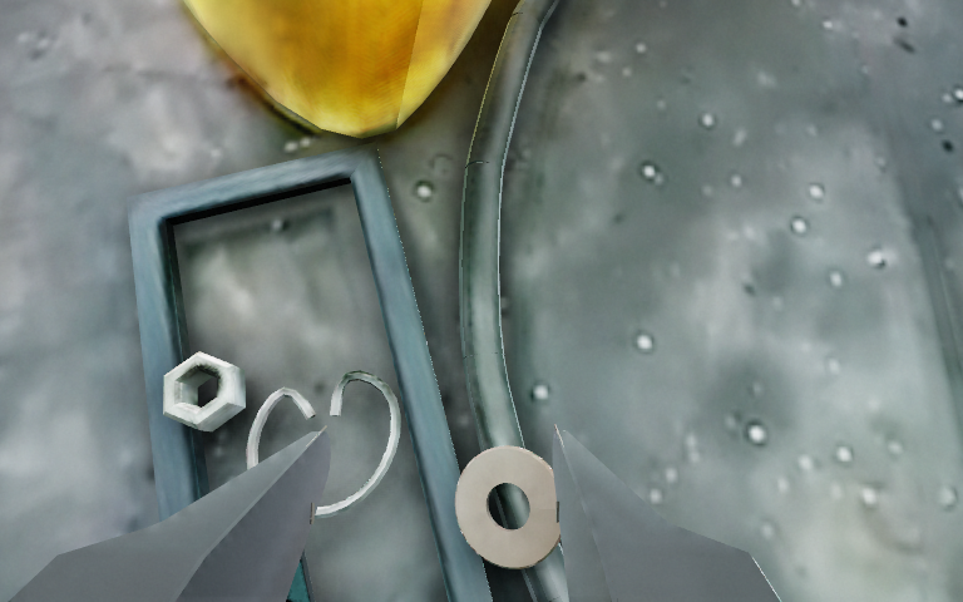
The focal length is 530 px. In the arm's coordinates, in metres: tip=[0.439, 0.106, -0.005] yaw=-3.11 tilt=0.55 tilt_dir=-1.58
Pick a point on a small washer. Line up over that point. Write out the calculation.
Small washer: at (472, 522)
Going straight down, the gripper lands at: (447, 448)
Offset right in the image ≈ 0.006 m
Offset up in the image ≈ -0.014 m
Image right, in the arm's axes = (cos(yaw), sin(yaw)) = (cos(-3.11), sin(-3.11)) = (-1.000, -0.032)
Image up, in the arm's axes = (-sin(yaw), cos(yaw)) = (0.032, -1.000)
Move = offset right × image right + offset up × image up = 0.006 × (-1.000, -0.032) + (-0.014) × (0.032, -1.000) = (-0.006, 0.014) m
New position = tip + move = (0.439, 0.106) + (-0.006, 0.014) = (0.433, 0.120) m
Length of the move = √((-0.006)² + 0.014²) = 0.015 m
Already lined up (within 0.02 m)? 0.015 < 0.02, so yes
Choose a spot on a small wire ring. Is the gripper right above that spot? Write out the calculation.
Small wire ring: at (350, 501)
Going straight down, the gripper lands at: (447, 448)
Offset right in the image ≈ -0.020 m
Offset up in the image ≈ -0.010 m
Image right, in the arm's axes = (cos(yaw), sin(yaw)) = (cos(-3.11), sin(-3.11)) = (-1.000, -0.032)
Image up, in the arm's axes = (-sin(yaw), cos(yaw)) = (0.032, -1.000)
Move = offset right × image right + offset up × image up = -0.020 × (-1.000, -0.032) + (-0.010) × (0.032, -1.000) = (0.020, 0.011) m
New position = tip + move = (0.439, 0.106) + (0.020, 0.011) = (0.459, 0.117) m
Length of the move = √(0.020² + 0.011²) = 0.023 m
Lined up (within 0.02 m)? 0.023 ≥ 0.02, so no
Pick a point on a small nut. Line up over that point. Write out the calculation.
Small nut: at (228, 403)
Going straight down, the gripper lands at: (447, 448)
Offset right in the image ≈ -0.046 m
Offset up in the image ≈ 0.009 m
Image right, in the arm's axes = (cos(yaw), sin(yaw)) = (cos(-3.11), sin(-3.11)) = (-1.000, -0.032)
Image up, in the arm's axes = (-sin(yaw), cos(yaw)) = (0.032, -1.000)
Move = offset right × image right + offset up × image up = -0.046 × (-1.000, -0.032) + 0.009 × (0.032, -1.000) = (0.046, -0.008) m
New position = tip + move = (0.439, 0.106) + (0.046, -0.008) = (0.485, 0.098) m
Length of the move = √(0.046² + (-0.008)²) = 0.047 m
Already lined up (within 0.02 m)? 0.047 ≥ 0.02, so no
